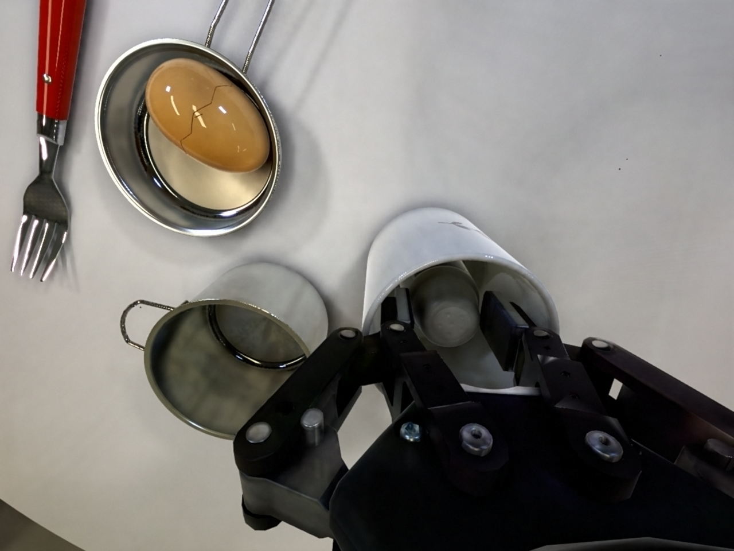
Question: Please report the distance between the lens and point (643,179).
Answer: 8.0 in

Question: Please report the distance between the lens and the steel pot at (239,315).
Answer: 9.6 in

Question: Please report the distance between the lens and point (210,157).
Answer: 6.5 in

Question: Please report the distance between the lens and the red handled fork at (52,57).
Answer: 6.9 in

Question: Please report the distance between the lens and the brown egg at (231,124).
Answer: 6.3 in

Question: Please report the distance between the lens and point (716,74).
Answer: 7.1 in

